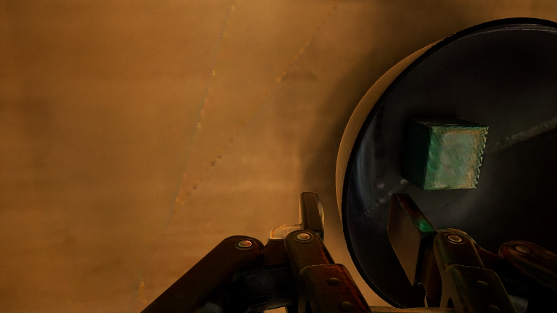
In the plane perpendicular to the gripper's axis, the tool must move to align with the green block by 54 millimetres to the right and 15 millimetres up.
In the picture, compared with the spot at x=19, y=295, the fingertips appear higher.
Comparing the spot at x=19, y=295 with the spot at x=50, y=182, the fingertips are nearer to the spot at x=50, y=182.
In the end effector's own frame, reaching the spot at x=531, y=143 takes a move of 134 millimetres to the right, 5 millimetres up and 97 millimetres forward.
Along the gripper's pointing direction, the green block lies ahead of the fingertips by 65 millimetres.
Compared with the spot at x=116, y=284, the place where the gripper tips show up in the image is higher.
